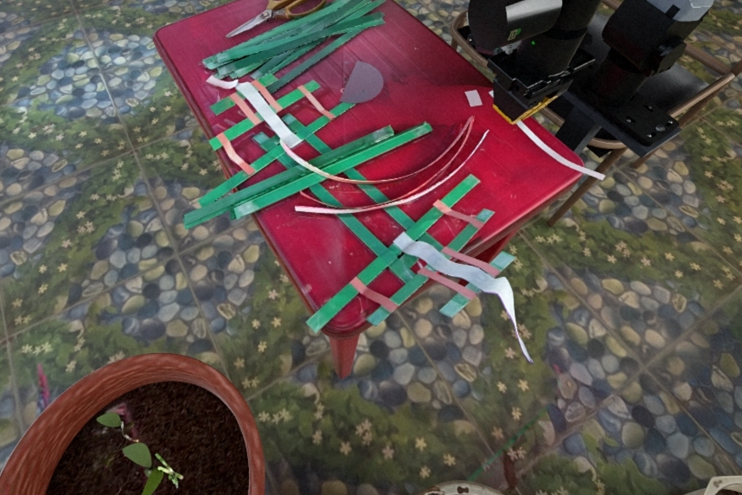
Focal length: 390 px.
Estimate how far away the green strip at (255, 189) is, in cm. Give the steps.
Real span ≈ 16.7 cm
Edges: (185, 220), (305, 167)
Apparent span = √((305 − 185)² + (220 − 167)²) = 131 px
Distance = focal length × real span ÷ apparent span = 390 × 16.7 ÷ 131 = 49.7 cm
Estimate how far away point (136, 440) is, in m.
0.612
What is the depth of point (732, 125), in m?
1.259
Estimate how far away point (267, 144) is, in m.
0.559
